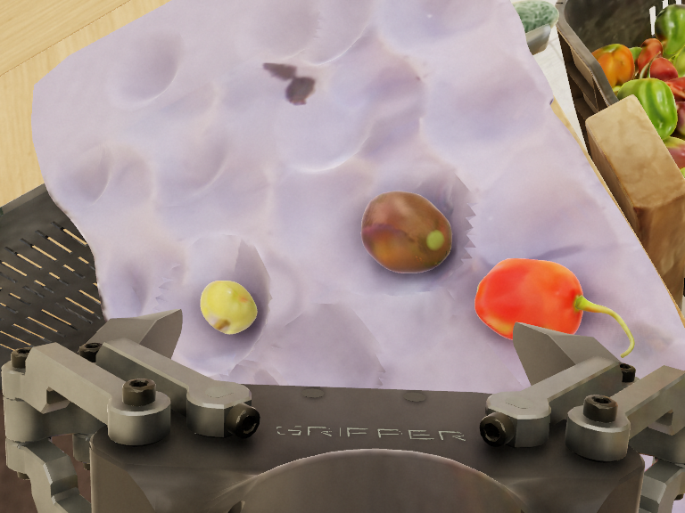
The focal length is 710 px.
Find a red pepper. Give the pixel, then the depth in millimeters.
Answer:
(515, 280), 304 millimeters

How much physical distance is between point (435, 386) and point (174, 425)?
229 millimetres

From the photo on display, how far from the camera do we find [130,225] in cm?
43.1

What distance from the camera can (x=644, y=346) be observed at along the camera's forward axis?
0.972ft

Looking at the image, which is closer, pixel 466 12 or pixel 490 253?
pixel 490 253

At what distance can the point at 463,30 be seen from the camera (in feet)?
1.284

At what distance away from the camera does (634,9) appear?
743 mm

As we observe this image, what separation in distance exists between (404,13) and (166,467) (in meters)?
0.363

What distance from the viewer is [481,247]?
1.129 ft

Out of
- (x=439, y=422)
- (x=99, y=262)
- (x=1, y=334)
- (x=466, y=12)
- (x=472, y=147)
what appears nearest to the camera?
(x=439, y=422)

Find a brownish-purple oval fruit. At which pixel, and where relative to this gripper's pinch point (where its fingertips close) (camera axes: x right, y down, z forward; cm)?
(412,233), offset (3.2, -3.0, 10.3)

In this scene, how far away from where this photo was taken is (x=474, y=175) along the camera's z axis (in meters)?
0.353

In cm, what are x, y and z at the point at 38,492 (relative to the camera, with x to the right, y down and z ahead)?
(-6.2, 4.8, 14.5)

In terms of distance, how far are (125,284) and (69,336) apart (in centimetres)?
29.1

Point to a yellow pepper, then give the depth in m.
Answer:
(229,300), 0.388 m

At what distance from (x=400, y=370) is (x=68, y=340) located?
1.490 feet

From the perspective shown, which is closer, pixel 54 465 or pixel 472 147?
pixel 54 465

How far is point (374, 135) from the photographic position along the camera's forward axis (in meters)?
0.386

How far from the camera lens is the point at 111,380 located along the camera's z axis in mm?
125

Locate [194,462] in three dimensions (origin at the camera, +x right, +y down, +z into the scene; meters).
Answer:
(-0.023, 0.032, 0.111)
